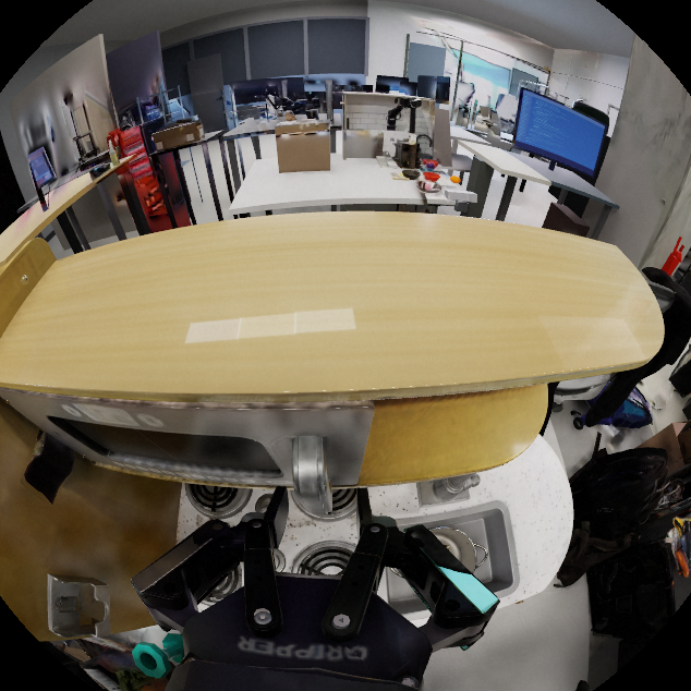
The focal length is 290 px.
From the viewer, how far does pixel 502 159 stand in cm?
122.4

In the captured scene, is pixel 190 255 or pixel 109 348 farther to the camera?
pixel 190 255

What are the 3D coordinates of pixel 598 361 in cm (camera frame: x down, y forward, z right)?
(0.9, 11.9, 13.9)

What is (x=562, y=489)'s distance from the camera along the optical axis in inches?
17.04

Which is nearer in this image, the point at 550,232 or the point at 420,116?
the point at 550,232

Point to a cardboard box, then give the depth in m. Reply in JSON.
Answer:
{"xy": [301, 156], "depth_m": 1.331}

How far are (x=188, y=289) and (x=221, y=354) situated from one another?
0.059m

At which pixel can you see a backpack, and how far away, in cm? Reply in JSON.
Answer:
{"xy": [609, 485], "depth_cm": 62.3}

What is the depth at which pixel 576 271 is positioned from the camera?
0.565 ft

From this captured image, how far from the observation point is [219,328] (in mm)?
131

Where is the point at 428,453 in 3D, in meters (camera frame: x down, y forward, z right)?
(0.106, 0.267, 0.082)

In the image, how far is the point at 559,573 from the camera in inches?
25.80

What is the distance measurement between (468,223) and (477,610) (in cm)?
23.7

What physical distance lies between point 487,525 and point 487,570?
0.096m

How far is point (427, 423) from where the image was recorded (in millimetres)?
288

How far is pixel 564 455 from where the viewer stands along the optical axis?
100.8cm

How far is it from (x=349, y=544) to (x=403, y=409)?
27.5 centimetres

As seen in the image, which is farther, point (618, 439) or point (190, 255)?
point (618, 439)

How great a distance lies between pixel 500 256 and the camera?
0.575 ft
